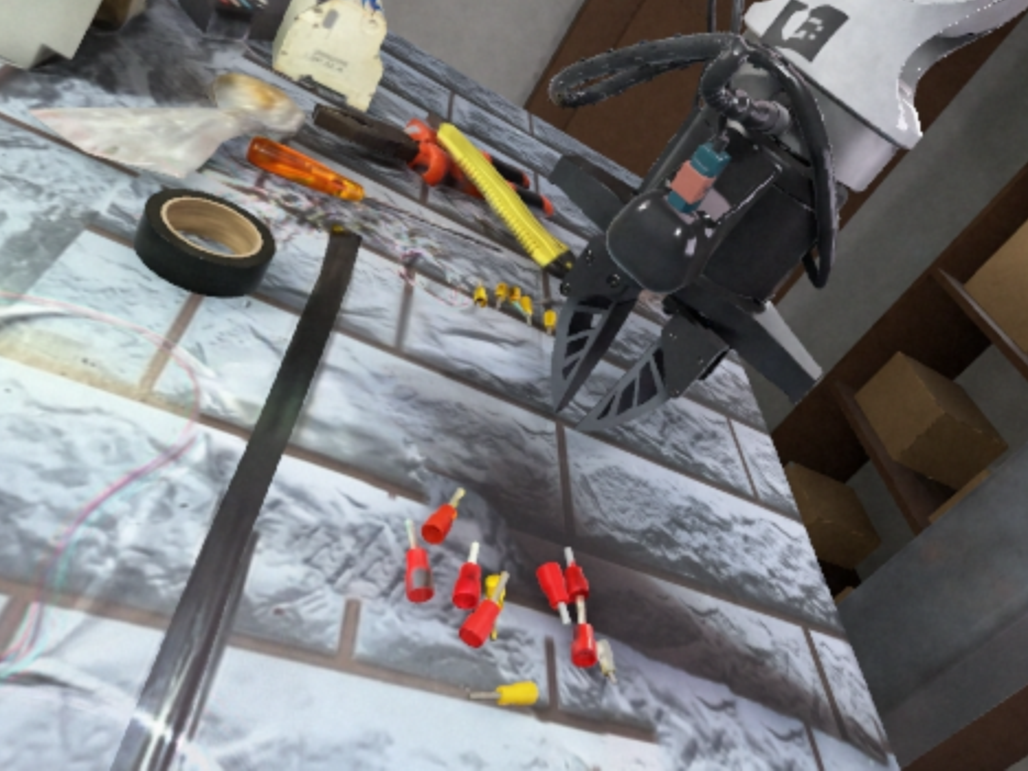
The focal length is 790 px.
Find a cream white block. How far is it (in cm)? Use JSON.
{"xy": [343, 58], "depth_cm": 57.8}
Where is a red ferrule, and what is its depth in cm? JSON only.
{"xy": [420, 574], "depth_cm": 29.9}
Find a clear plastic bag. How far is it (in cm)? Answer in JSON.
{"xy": [271, 110], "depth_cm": 46.9}
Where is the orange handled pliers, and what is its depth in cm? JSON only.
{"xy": [436, 174], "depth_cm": 57.1}
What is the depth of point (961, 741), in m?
1.471
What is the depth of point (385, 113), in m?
0.639
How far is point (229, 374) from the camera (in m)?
0.333
